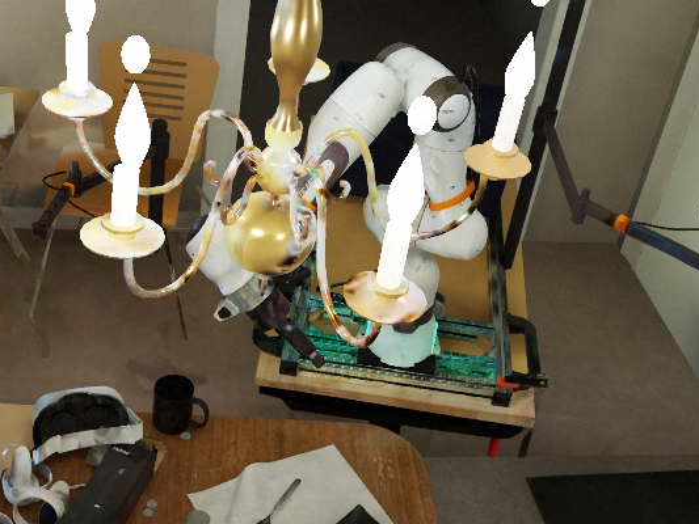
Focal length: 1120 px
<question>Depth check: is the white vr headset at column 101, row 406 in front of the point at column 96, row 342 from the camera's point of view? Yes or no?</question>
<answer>Yes</answer>
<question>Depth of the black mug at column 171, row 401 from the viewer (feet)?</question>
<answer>7.3ft</answer>
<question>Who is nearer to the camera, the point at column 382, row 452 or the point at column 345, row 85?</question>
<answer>The point at column 345, row 85</answer>
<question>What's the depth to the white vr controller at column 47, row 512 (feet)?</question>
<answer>6.7ft</answer>
